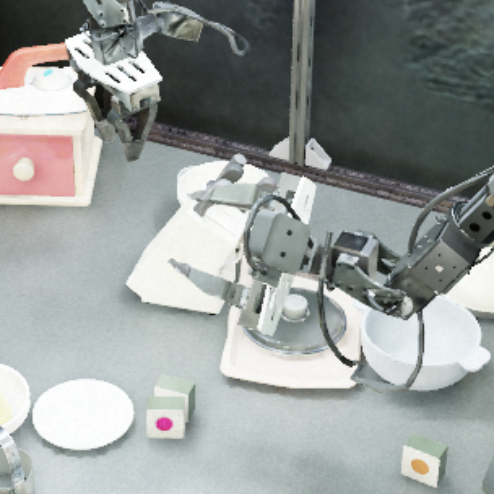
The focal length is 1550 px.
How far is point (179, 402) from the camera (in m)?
1.538
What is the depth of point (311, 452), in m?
1.528
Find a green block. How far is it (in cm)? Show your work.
Position in the image: (163, 421)
Edge pixels: (165, 396), (165, 438)
Size in the image = 438 - 396 = 42 px
True size ≈ 4.3 cm
Distance = focal length · true size / size in the image = 1550 · 4.3 / 42 = 158.7 cm
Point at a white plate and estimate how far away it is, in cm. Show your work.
Position in the image: (93, 405)
Edge pixels: (32, 415), (132, 415)
Size in the image = 132 - 32 = 100 px
True size ≈ 10.1 cm
Distance = focal length · true size / size in the image = 1550 · 10.1 / 100 = 156.6 cm
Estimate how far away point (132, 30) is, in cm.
166.9
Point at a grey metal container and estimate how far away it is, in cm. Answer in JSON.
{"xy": [26, 489], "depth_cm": 146.0}
